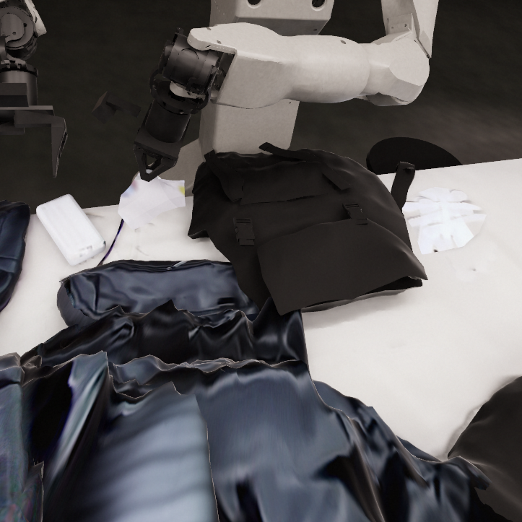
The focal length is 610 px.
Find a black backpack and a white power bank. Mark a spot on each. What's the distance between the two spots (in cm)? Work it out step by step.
Black backpack: at (286, 219), depth ≈ 110.2 cm
White power bank: at (70, 229), depth ≈ 107.0 cm
Gap across the image ≈ 38.4 cm
Depth gap = 110.2 - 107.0 = 3.2 cm
Straight-line distance = √(gap across the image² + depth gap²) = √(38.4² + 3.2²) = 38.5 cm
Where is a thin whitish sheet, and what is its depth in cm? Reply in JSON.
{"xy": [138, 195], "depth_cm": 99.4}
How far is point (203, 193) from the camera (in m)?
1.153
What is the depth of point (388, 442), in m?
0.734
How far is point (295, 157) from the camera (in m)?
1.226
